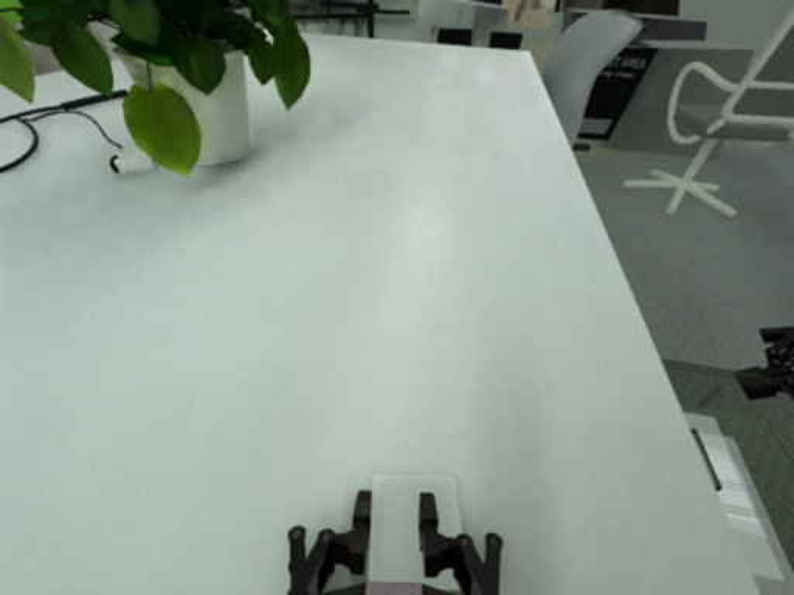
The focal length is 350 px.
* **hand-cam up/down offset from the tool axis to the spot at (141,101) (centimetres; positive means up):** +27.5
* **the spot at (141,101) sideways distance from gripper (centimetres; count right as positive):** -25.9
* **lateral move to align with the spot at (787,366) (centimetres; positive means right):** +29.9
* **lateral and vertical fingertip move to the spot at (790,337) (centimetres; count right and up as positive):** [+30.9, +6.1]
